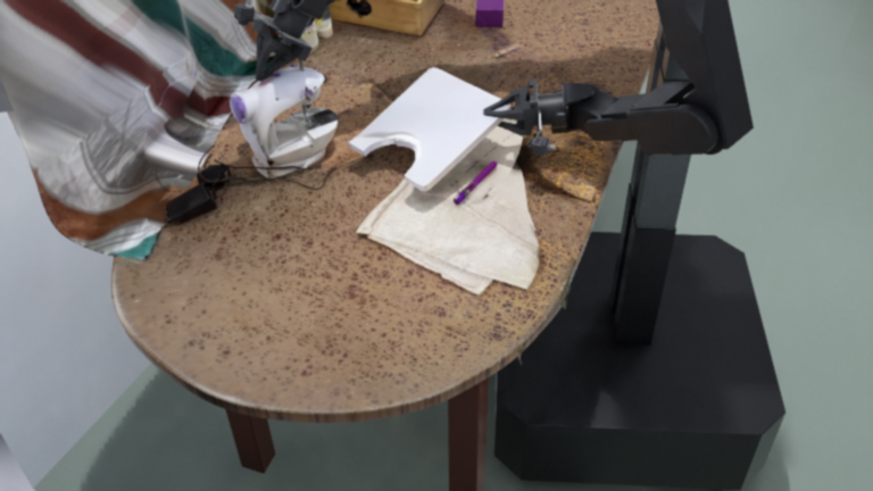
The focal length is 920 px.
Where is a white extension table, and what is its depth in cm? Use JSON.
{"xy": [438, 122], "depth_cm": 169.8}
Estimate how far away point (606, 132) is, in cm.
159.9
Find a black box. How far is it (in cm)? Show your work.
Pixel: (180, 208)
Edges: (167, 216), (211, 194)
Size in the image = √((211 − 167)² + (216 − 194)²) = 49 px
Real size ≈ 8.9 cm
Distance = focal length × real size / size in the image = 920 × 8.9 / 49 = 167.1 cm
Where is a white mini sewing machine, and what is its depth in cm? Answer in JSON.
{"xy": [285, 149], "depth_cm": 169.6}
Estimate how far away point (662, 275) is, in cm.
191.3
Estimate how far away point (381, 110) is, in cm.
187.6
